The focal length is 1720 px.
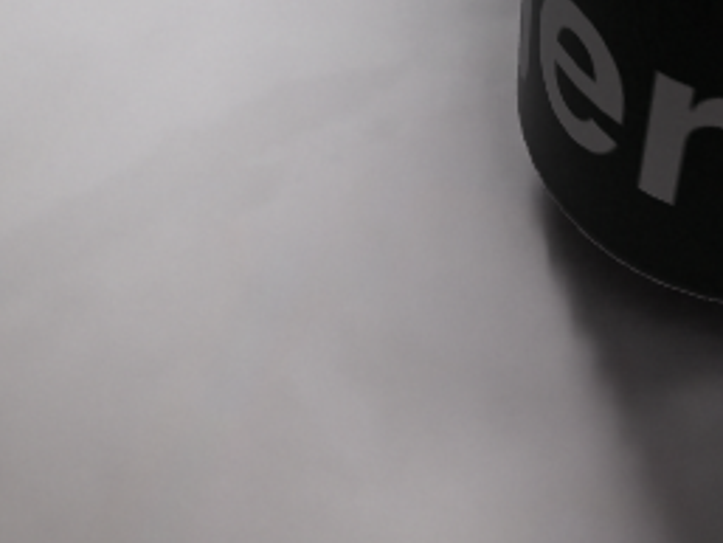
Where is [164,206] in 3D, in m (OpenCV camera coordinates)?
(-0.024, -0.008, 0.209)

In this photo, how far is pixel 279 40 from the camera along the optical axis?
0.221 m

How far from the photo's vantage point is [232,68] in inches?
8.63

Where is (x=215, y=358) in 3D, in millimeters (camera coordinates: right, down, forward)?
(-17, 10, 198)

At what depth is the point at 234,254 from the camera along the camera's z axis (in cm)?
20.5

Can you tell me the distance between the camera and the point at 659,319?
0.649ft

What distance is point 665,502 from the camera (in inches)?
7.34

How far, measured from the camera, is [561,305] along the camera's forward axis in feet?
0.654

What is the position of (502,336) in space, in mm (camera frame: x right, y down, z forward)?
(16, 7, 198)

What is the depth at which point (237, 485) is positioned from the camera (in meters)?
0.190

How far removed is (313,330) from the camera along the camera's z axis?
0.199m

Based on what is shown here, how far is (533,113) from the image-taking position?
19.2cm
